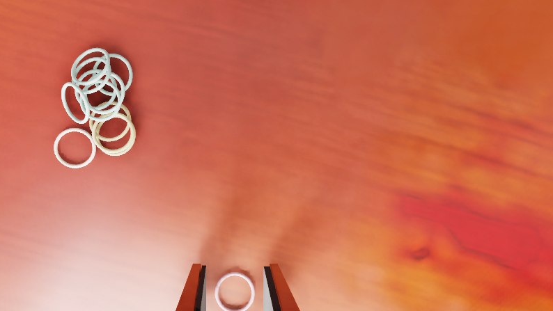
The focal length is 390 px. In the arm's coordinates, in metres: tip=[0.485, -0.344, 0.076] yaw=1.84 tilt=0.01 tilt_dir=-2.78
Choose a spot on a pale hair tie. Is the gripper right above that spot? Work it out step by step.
Pale hair tie: pixel (80, 130)
Going straight down, the gripper lands at: (235, 281)
Offset right in the image ≈ -0.076 m
Offset up in the image ≈ 0.077 m
Image right, in the arm's axes = (cos(yaw), sin(yaw)) = (cos(1.84), sin(1.84)) = (-0.266, 0.964)
Image up, in the arm's axes = (-sin(yaw), cos(yaw)) = (-0.964, -0.266)
Move = offset right × image right + offset up × image up = -0.076 × (-0.266, 0.964) + 0.077 × (-0.964, -0.266) = (-0.054, -0.094) m
Target = tip + move = (0.485, -0.344) + (-0.054, -0.094) = (0.431, -0.438) m
Distance to move = √((-0.054)² + (-0.094)²) = 0.108 m
Lined up (within 0.02 m)? 0.108 ≥ 0.02, so no
